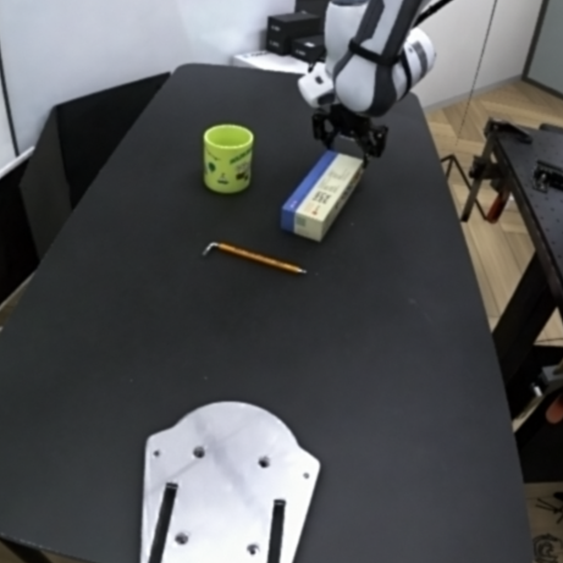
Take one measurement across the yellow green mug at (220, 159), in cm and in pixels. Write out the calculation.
True span ≈ 8.3 cm
Endpoints: (204, 159), (251, 159)
Apparent span = 251 − 204 = 47 px
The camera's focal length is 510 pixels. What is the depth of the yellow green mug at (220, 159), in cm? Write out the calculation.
Distance = focal length × true span ÷ apparent span = 510 × 8.3 ÷ 47 = 90.1 cm
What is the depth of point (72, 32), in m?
1.337
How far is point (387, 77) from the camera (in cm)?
62.6
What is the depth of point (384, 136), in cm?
86.6
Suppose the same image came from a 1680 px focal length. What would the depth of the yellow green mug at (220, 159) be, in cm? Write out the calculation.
Distance = focal length × true span ÷ apparent span = 1680 × 8.3 ÷ 47 = 296.7 cm
